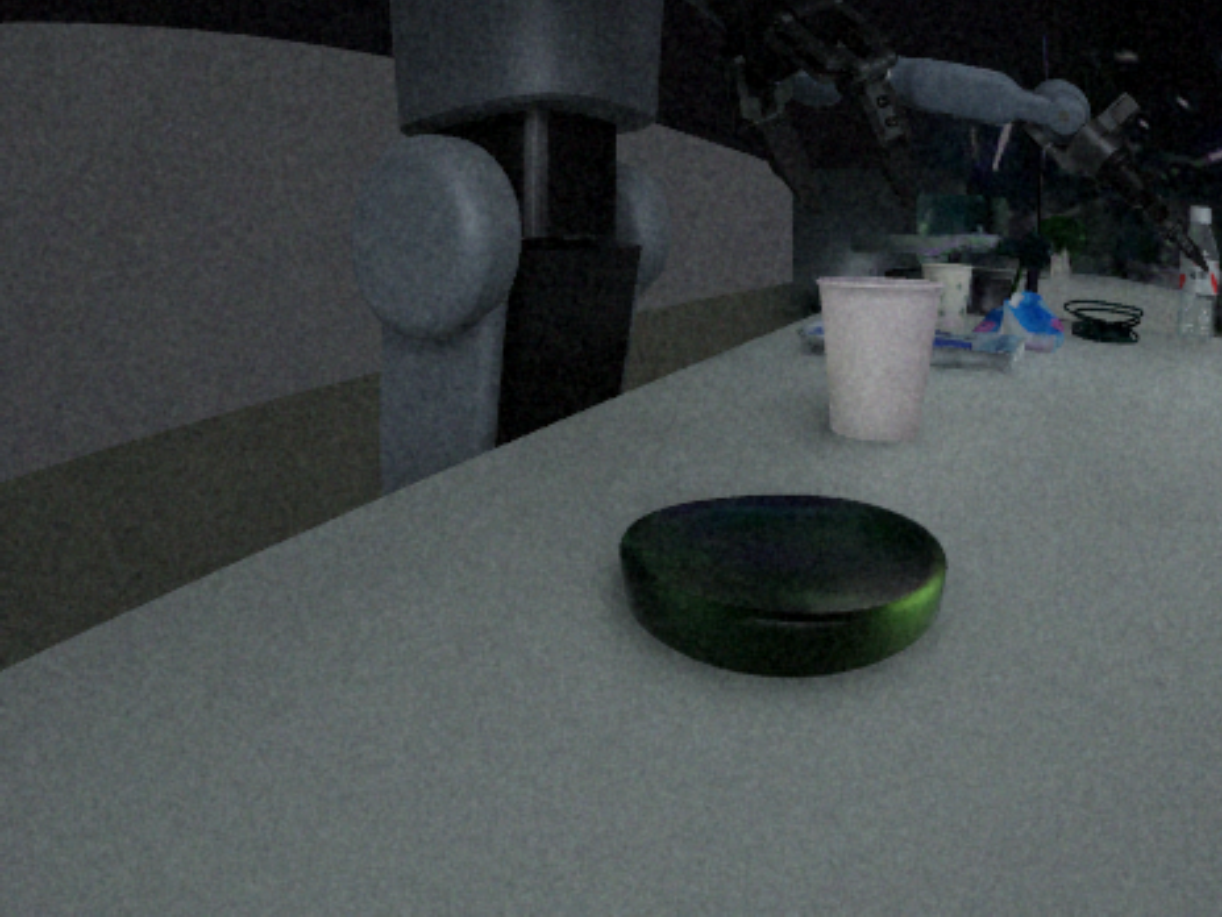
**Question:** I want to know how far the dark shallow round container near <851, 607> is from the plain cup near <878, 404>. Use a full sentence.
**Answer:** A straight line from the dark shallow round container near <851, 607> to the plain cup near <878, 404> would be 201 millimeters long.

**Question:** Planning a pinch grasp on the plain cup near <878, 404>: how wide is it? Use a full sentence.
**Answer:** From the image, the width of the plain cup near <878, 404> is estimated at 57 millimeters.

